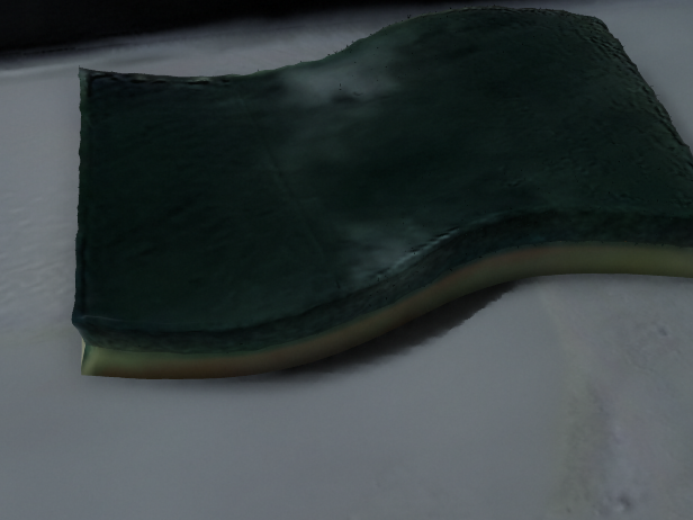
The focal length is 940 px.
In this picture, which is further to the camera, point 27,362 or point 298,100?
point 298,100

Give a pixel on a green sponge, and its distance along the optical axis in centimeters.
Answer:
[249, 280], 15.2 centimeters

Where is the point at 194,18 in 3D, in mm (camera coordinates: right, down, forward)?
(-35, -56, 216)

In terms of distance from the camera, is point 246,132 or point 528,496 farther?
point 246,132

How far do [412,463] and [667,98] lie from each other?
11.0cm

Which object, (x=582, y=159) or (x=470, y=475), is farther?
(x=582, y=159)

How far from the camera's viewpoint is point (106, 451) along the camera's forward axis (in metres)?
0.148

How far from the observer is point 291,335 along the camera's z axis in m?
0.152

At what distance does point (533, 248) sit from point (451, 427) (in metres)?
0.037

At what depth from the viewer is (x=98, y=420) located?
152mm

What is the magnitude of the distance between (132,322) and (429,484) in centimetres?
5.2

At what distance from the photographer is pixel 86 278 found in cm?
15.2

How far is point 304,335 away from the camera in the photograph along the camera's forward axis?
6.04 inches

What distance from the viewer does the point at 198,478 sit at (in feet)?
0.476

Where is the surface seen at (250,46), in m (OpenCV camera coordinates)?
(-0.023, -0.050, 0.219)

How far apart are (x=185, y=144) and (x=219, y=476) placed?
0.203 feet

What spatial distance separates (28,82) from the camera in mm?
210

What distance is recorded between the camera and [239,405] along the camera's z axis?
15.4 cm
